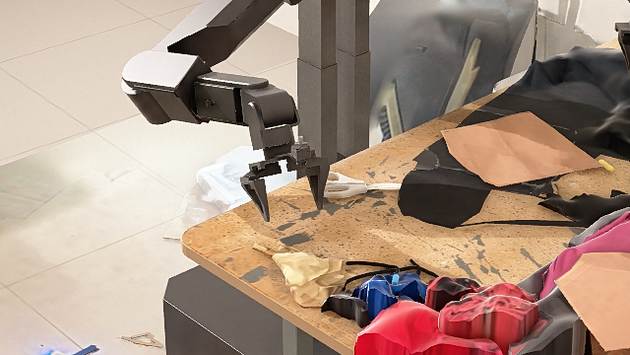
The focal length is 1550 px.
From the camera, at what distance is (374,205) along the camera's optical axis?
9.212ft

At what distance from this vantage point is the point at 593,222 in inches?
108.17

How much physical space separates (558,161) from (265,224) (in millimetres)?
591

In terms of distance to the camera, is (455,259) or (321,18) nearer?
(455,259)

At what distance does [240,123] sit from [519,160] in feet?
1.912

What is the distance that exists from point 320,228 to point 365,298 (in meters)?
0.292

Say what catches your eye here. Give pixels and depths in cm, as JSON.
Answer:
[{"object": "beige fabric scrap", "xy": [306, 270], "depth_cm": 257.2}, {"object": "black fabric offcut", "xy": [583, 212], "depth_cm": 277.0}, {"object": "white handled scissors", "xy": [357, 188], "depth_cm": 283.6}]

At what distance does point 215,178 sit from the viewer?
4423mm

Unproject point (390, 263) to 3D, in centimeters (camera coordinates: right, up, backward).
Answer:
(12.8, -14.6, -263.5)

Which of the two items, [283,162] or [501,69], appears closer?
[501,69]

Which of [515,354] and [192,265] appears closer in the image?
[515,354]

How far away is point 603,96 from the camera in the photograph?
3196 millimetres

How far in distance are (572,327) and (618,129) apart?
87.5 centimetres

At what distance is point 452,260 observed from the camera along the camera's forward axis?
2.643 metres

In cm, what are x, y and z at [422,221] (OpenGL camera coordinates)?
(19.1, -7.8, -275.6)

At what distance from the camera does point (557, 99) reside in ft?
10.448

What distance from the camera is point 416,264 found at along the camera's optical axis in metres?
2.617

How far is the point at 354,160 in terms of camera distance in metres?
2.959
